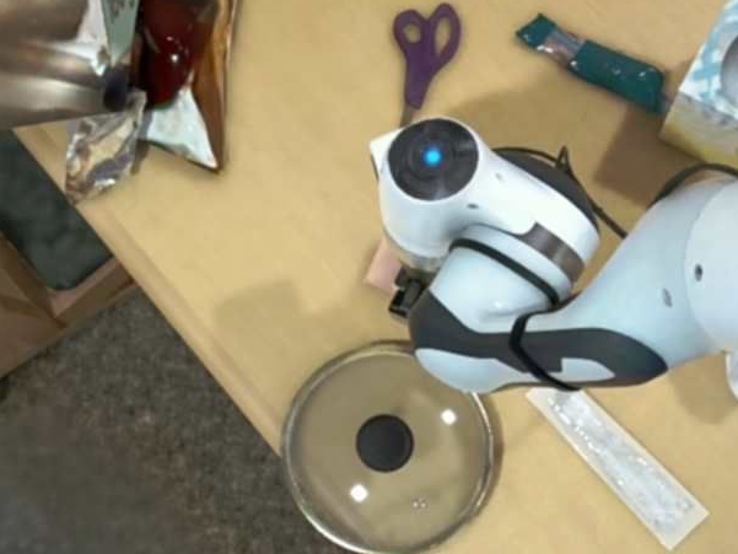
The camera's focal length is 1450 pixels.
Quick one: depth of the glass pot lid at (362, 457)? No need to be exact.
~1.3 m.
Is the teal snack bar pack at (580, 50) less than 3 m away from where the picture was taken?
Yep.
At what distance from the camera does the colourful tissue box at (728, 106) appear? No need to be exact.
~1.4 m.
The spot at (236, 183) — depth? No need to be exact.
~1.5 m.
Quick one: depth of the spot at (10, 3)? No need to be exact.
~1.5 m.
